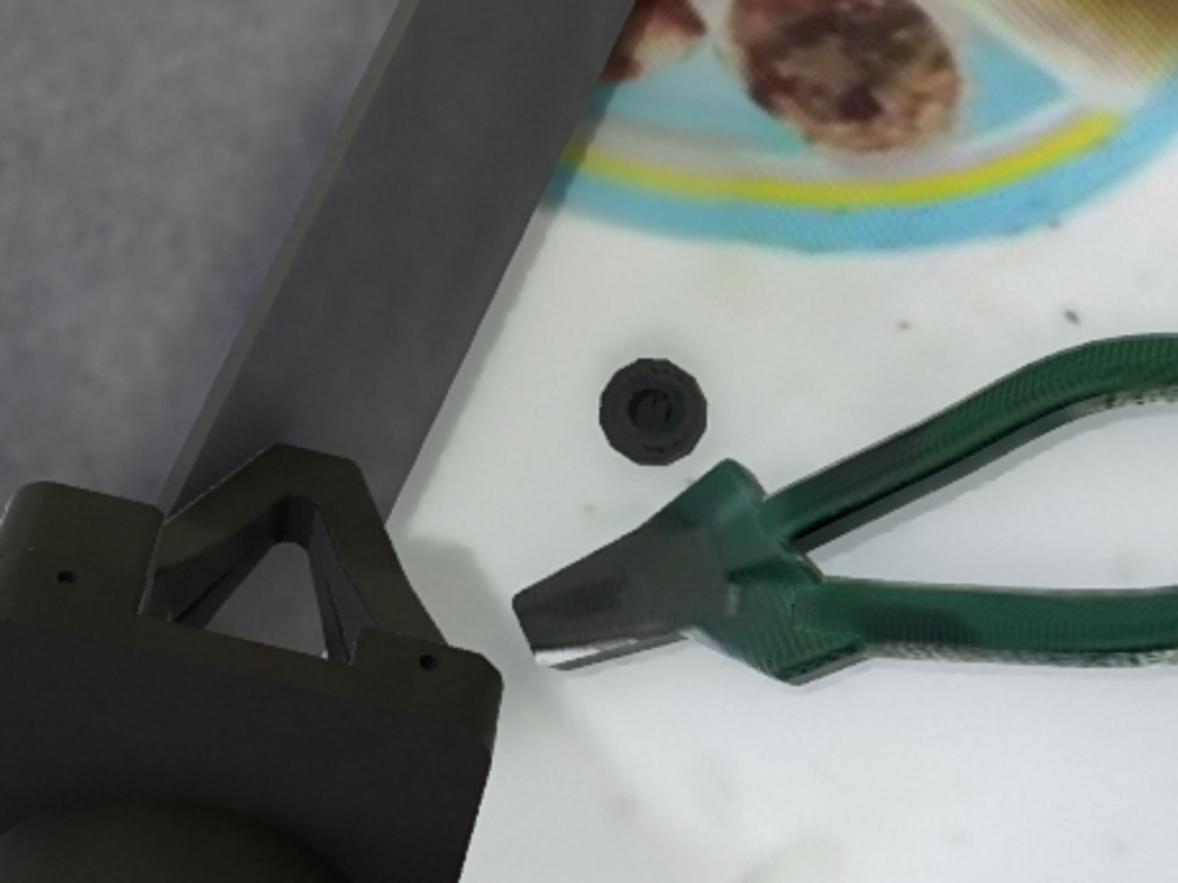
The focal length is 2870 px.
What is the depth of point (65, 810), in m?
0.354
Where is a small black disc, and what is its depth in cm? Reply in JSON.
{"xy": [667, 403], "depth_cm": 50.7}
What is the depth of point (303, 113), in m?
0.436
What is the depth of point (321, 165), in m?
0.434
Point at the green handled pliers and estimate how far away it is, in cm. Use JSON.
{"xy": [754, 589], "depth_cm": 48.1}
